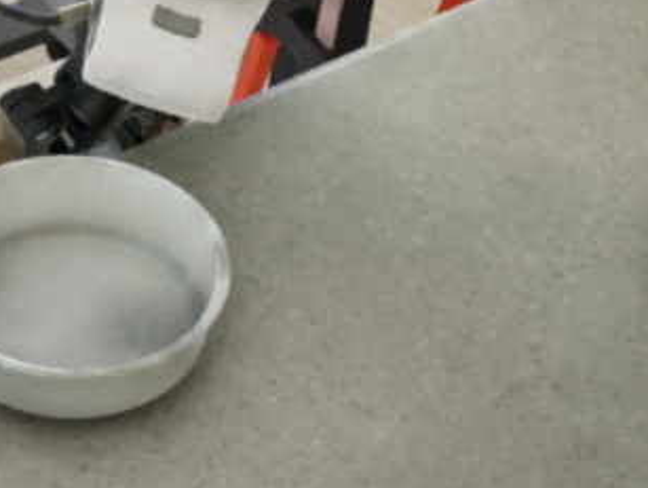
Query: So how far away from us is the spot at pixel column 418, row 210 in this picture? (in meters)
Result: 0.868 m.
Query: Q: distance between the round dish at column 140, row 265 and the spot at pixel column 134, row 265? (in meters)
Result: 0.003 m.
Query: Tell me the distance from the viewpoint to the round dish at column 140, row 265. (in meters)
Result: 0.814 m.
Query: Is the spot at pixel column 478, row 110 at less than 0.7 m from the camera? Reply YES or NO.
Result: NO.
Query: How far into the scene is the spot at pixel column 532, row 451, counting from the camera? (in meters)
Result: 0.763 m.
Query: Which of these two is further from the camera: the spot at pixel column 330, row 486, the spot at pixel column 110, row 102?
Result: The spot at pixel column 110, row 102.
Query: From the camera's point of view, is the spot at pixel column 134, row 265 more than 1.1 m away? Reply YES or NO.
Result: NO.
